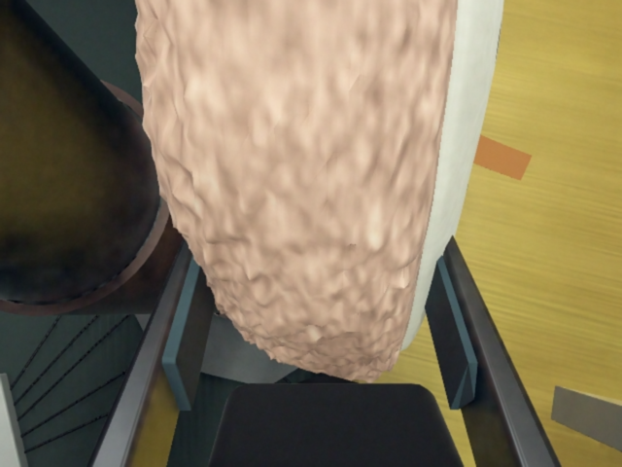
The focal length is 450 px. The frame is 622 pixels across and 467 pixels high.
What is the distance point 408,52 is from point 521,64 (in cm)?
36.8

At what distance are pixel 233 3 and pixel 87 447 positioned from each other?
122.4cm

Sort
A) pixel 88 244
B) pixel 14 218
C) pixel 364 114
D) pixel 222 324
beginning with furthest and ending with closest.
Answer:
pixel 222 324 > pixel 88 244 > pixel 14 218 > pixel 364 114

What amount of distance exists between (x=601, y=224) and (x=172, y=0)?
0.390 meters

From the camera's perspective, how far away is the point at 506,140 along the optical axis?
0.378 meters

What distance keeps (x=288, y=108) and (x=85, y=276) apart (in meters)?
0.246

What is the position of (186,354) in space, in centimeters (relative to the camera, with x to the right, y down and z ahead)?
(-2.9, 2.8, 10.5)

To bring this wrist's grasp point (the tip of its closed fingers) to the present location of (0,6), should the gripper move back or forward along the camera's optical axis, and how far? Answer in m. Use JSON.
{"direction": "forward", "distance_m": 0.025}

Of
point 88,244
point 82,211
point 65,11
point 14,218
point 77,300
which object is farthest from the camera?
point 65,11

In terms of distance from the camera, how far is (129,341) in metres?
1.090

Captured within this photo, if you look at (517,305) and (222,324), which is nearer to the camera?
(517,305)

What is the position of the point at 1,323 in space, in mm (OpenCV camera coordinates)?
(-761, 221, 1100)

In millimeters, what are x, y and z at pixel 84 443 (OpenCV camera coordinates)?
(-533, 492, 1051)

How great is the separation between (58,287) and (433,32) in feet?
0.878

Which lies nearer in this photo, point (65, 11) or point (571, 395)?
point (571, 395)

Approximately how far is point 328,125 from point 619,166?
389 millimetres

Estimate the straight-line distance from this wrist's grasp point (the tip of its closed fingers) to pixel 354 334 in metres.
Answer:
0.026

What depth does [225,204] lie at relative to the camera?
0.094m

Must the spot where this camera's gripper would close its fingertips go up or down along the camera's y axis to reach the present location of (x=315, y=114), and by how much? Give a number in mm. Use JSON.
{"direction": "up", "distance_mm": 30}

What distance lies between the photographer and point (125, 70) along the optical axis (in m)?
1.213

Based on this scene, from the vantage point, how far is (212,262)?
0.109m

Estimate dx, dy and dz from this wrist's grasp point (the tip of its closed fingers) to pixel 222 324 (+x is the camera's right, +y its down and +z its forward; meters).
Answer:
(-0.216, 0.210, 0.940)

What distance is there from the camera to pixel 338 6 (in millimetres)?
76

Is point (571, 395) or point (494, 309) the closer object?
point (571, 395)

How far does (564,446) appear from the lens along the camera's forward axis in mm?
336

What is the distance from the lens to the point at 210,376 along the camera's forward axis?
42.30 inches

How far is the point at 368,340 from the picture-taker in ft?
0.405
